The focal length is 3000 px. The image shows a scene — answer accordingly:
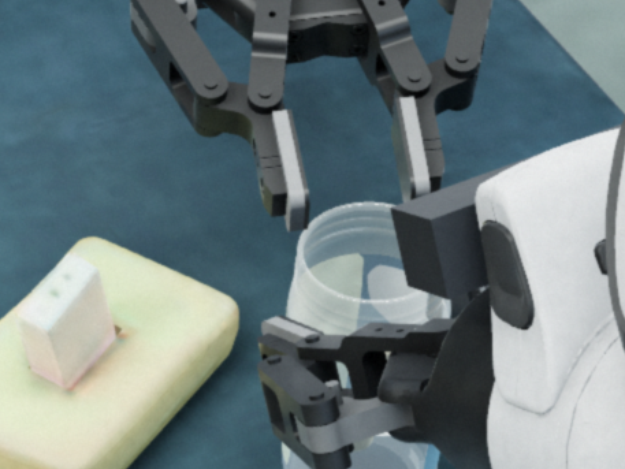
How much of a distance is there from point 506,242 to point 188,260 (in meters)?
0.343

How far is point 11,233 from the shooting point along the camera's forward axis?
1.199 meters

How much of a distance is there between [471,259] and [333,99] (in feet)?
1.282

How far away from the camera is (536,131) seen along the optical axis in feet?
4.115

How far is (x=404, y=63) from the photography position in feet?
3.415

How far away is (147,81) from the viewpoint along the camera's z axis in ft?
4.172

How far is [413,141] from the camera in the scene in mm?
1025

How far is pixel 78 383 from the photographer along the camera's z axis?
1.099 metres

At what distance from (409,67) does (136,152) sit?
0.226 metres

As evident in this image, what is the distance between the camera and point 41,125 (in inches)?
49.16

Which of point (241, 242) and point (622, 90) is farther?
point (622, 90)

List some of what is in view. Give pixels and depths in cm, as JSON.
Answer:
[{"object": "yellow sponge", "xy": [12, 446], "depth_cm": 107.3}, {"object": "small block", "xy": [58, 337], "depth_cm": 107.3}]

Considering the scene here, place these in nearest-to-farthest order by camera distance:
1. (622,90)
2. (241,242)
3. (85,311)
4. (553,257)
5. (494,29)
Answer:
1. (553,257)
2. (85,311)
3. (241,242)
4. (494,29)
5. (622,90)

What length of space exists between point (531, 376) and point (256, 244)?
13.59 inches

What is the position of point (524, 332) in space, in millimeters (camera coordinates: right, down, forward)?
(61, 28, 869)

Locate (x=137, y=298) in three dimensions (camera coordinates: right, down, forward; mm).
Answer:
(-66, 24, 1135)

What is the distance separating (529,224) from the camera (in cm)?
86.0

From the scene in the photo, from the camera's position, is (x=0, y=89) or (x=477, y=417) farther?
(x=0, y=89)
